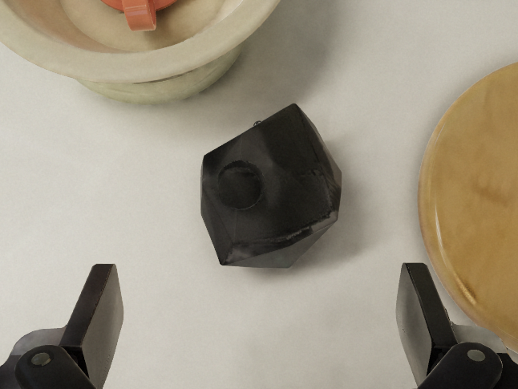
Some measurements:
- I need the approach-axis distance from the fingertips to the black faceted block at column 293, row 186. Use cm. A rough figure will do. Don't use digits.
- Six centimetres
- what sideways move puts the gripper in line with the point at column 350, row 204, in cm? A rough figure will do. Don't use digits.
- Right: five centimetres
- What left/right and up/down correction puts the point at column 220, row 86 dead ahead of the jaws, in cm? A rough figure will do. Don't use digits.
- Left: two centimetres, then up: one centimetre
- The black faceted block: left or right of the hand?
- Right
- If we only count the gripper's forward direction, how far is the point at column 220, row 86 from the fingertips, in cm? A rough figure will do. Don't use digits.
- Fifteen centimetres
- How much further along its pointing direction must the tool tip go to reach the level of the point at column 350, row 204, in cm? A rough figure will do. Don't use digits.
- Eleven centimetres
